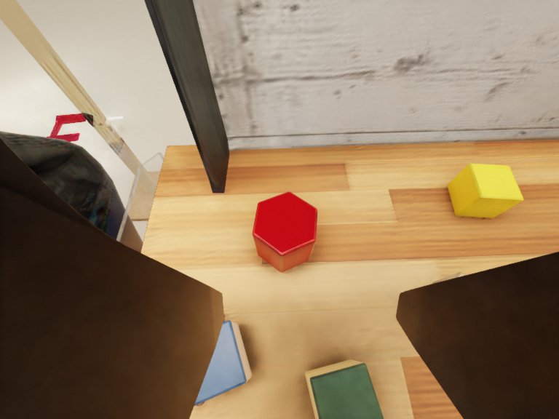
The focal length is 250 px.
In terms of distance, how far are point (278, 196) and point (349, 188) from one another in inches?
3.06

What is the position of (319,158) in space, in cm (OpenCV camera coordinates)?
(3.5, -4.5, 22.4)

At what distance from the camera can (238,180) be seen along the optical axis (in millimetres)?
213

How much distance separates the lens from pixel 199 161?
0.730 ft

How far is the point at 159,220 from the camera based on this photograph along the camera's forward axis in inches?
7.72

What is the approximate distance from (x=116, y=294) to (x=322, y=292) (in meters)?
0.150

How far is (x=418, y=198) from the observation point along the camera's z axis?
204 mm

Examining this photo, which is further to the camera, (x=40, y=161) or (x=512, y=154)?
(x=40, y=161)

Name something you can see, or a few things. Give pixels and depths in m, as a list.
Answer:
- yellow box [474, 196]: 0.176 m
- red block [274, 235]: 0.146 m

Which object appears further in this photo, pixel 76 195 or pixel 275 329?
pixel 76 195

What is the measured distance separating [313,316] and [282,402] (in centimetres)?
5.0

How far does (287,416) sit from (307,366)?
0.027 m

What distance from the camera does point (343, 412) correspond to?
0.116 meters

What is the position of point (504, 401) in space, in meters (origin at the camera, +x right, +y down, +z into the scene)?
(0.047, 0.040, 0.053)

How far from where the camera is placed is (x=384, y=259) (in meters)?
0.181

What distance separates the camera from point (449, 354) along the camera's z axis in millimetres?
68

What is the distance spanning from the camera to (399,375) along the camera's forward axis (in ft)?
0.486

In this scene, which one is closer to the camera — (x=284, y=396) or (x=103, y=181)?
(x=284, y=396)
